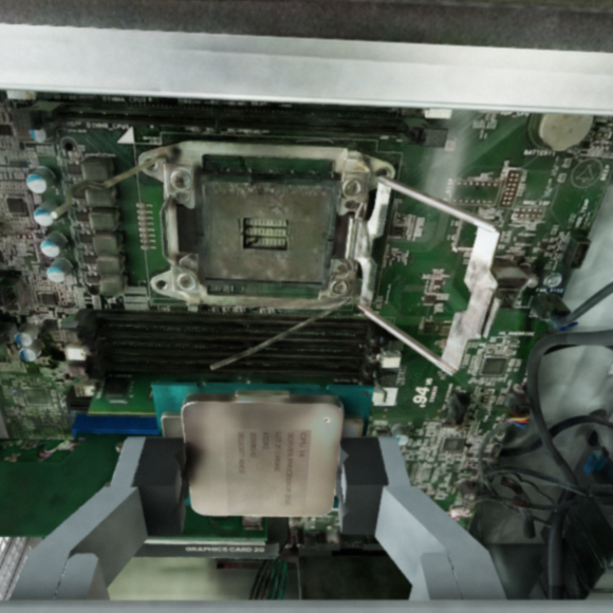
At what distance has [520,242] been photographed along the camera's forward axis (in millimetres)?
243

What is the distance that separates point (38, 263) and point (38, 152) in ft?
0.168

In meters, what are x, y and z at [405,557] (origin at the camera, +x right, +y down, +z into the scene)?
(0.022, 0.056, 0.117)

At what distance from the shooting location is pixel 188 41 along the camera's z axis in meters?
0.055

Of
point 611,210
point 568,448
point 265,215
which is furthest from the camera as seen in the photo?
point 568,448

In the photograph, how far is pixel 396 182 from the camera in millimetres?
200

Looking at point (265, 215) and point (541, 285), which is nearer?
point (265, 215)

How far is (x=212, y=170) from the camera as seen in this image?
0.214 m

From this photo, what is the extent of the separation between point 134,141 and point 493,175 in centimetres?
14.7

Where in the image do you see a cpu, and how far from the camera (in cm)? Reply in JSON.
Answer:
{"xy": [264, 433], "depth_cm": 12.6}

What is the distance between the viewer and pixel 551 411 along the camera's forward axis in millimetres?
320

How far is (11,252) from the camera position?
8.87 inches

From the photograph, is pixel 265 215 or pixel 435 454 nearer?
pixel 265 215

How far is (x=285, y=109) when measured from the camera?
0.204m

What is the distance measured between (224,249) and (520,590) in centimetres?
31.0

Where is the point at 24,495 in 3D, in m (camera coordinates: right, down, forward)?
(-0.132, 0.089, 0.236)

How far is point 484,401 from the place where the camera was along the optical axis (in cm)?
29.4

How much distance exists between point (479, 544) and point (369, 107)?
160mm
